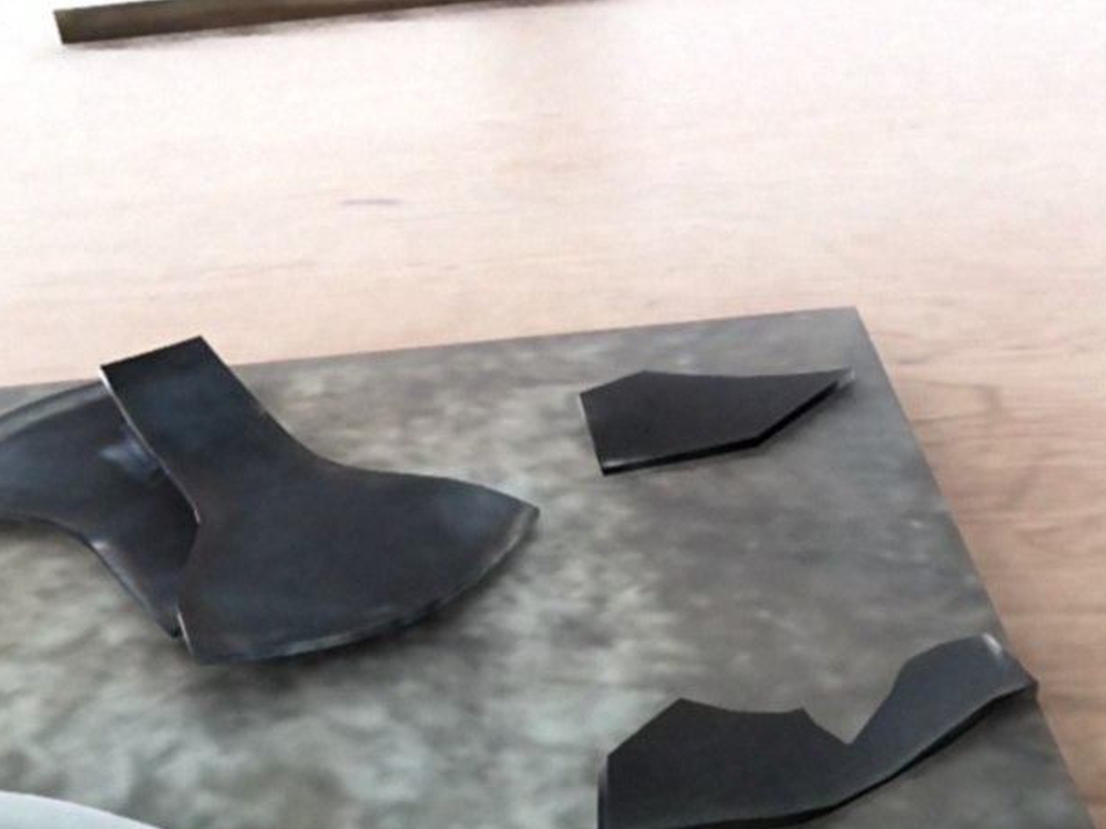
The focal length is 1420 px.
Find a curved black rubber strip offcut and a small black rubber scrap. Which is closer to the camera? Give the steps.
Curved black rubber strip offcut: at (738, 788), depth ≈ 16.4 cm
Small black rubber scrap: at (640, 434), depth ≈ 24.1 cm
Comparison: 16.4 < 24.1
Closer: curved black rubber strip offcut
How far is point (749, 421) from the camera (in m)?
0.241
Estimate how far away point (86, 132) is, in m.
0.476
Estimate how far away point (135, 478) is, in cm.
24.1
